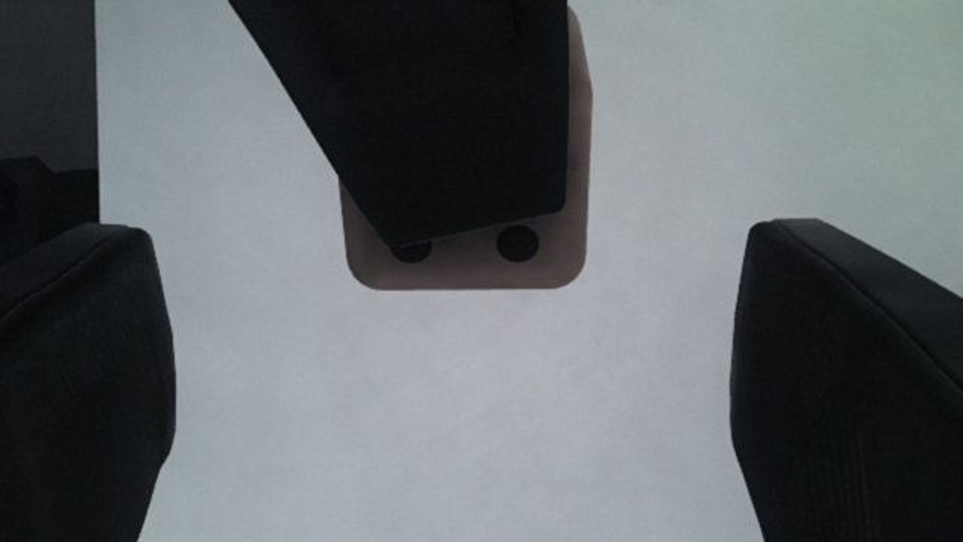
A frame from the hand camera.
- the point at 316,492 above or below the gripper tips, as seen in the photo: below
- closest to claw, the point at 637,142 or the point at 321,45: the point at 321,45
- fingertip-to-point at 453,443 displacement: left: 5 millimetres, then down: 113 millimetres, then forward: 126 millimetres
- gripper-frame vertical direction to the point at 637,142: down
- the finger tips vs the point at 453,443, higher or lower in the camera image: higher
